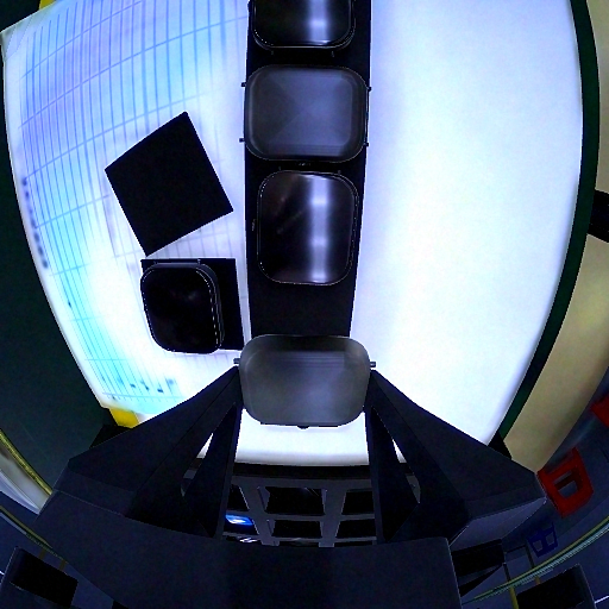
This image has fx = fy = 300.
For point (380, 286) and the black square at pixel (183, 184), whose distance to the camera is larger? Point (380, 286).
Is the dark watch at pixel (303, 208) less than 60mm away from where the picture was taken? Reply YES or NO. NO.
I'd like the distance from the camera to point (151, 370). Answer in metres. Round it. About 0.18m.
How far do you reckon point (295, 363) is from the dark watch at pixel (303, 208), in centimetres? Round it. About 6cm.
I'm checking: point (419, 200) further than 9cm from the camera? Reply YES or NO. YES.
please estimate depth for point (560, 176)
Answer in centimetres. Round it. About 11cm.
